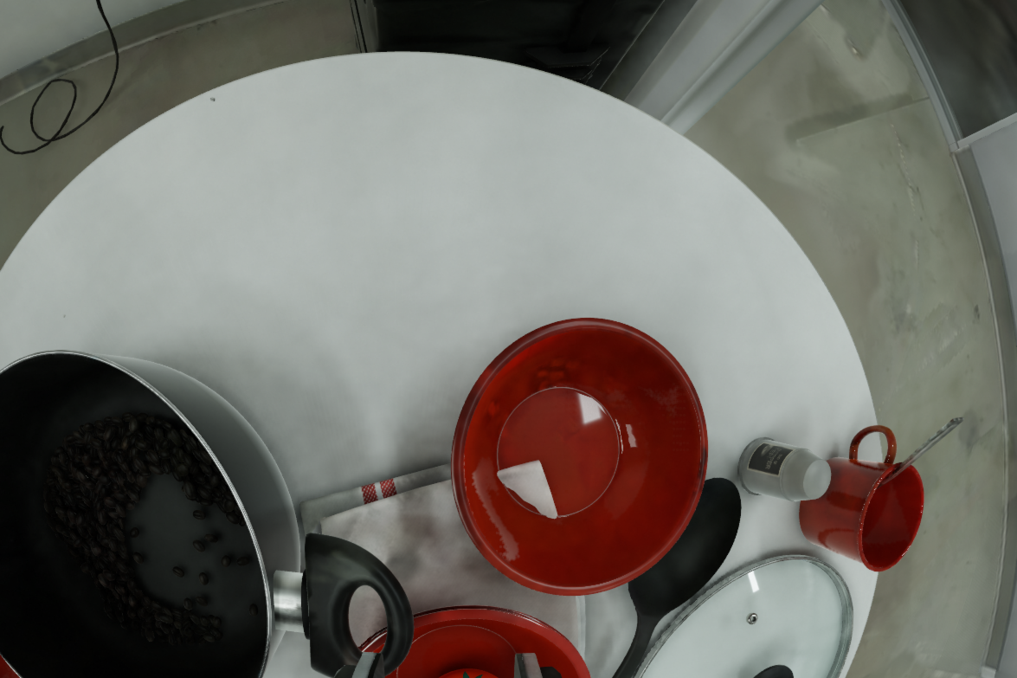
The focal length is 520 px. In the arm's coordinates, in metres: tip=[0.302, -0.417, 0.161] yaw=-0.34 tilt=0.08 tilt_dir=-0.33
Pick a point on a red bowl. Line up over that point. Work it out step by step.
Red bowl: pixel (598, 426)
Where the gripper would land: (435, 532)
Error right in the picture ≈ 0.111 m
Error up in the picture ≈ 0.068 m
Picture right, in the arm's axes = (cos(yaw), sin(yaw)) = (cos(-0.34), sin(-0.34)) = (0.943, -0.333)
Picture up, in the arm's axes = (-sin(yaw), cos(yaw)) = (0.333, 0.943)
Move = error right × picture right + error up × picture up = 0.111 × (0.943, -0.333) + 0.068 × (0.333, 0.943) = (0.127, 0.027) m
Goal = tip + move = (0.302, -0.417) + (0.127, 0.027) = (0.429, -0.390) m
Length of the move = √(0.127² + 0.027²) = 0.130 m
Lined up before moving (within 0.02 m)? 0.130 ≥ 0.02, so no
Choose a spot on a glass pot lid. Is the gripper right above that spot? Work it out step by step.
Glass pot lid: pixel (725, 655)
Where the gripper would land: (435, 532)
Error right in the picture ≈ 0.222 m
Error up in the picture ≈ -0.123 m
Picture right, in the arm's axes = (cos(yaw), sin(yaw)) = (cos(-0.34), sin(-0.34)) = (0.943, -0.333)
Picture up, in the arm's axes = (-sin(yaw), cos(yaw)) = (0.333, 0.943)
Move = error right × picture right + error up × picture up = 0.222 × (0.943, -0.333) + (-0.123) × (0.333, 0.943) = (0.168, -0.190) m
Goal = tip + move = (0.302, -0.417) + (0.168, -0.190) = (0.470, -0.607) m
Length of the move = √(0.168² + (-0.190)²) = 0.254 m
Lined up (within 0.02 m)? 0.254 ≥ 0.02, so no
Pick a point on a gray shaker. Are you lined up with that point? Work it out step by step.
Gray shaker: pixel (802, 482)
Where the gripper would land: (435, 532)
Error right in the picture ≈ 0.239 m
Error up in the picture ≈ 0.026 m
Picture right, in the arm's axes = (cos(yaw), sin(yaw)) = (cos(-0.34), sin(-0.34)) = (0.943, -0.333)
Picture up, in the arm's axes = (-sin(yaw), cos(yaw)) = (0.333, 0.943)
Move = error right × picture right + error up × picture up = 0.239 × (0.943, -0.333) + 0.026 × (0.333, 0.943) = (0.234, -0.055) m
Goal = tip + move = (0.302, -0.417) + (0.234, -0.055) = (0.536, -0.472) m
Length of the move = √(0.234² + (-0.055)²) = 0.240 m
Lined up (within 0.02 m)? 0.240 ≥ 0.02, so no
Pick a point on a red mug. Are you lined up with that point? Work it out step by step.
Red mug: pixel (885, 514)
Where the gripper would land: (435, 532)
Error right in the picture ≈ 0.375 m
Error up in the picture ≈ -0.029 m, ignoring height (the point only appears above the landing spot because of the viewpoint)
Picture right, in the arm's axes = (cos(yaw), sin(yaw)) = (cos(-0.34), sin(-0.34)) = (0.943, -0.333)
Picture up, in the arm's axes = (-sin(yaw), cos(yaw)) = (0.333, 0.943)
Move = error right × picture right + error up × picture up = 0.375 × (0.943, -0.333) + (-0.029) × (0.333, 0.943) = (0.344, -0.152) m
Goal = tip + move = (0.302, -0.417) + (0.344, -0.152) = (0.646, -0.569) m
Length of the move = √(0.344² + (-0.152)²) = 0.376 m
Lined up (within 0.02 m)? 0.376 ≥ 0.02, so no
